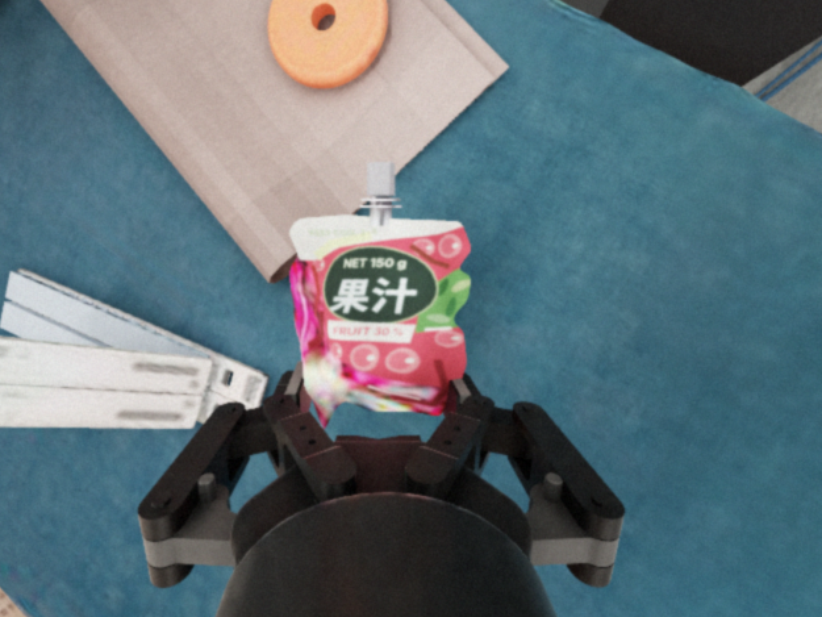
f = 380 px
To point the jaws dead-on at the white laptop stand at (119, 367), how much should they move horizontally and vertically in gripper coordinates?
To line the gripper up with the white laptop stand at (119, 367) in its own frame, it should move 181 millimeters to the left and 24 millimeters down.

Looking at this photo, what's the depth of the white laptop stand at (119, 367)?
The estimated depth of the white laptop stand from the camera is 271 millimeters.

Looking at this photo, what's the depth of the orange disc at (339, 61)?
The estimated depth of the orange disc from the camera is 260 millimeters.

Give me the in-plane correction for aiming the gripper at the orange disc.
Aiming the tool tip at the orange disc without moving forward requires 23 millimeters to the left and 183 millimeters up.

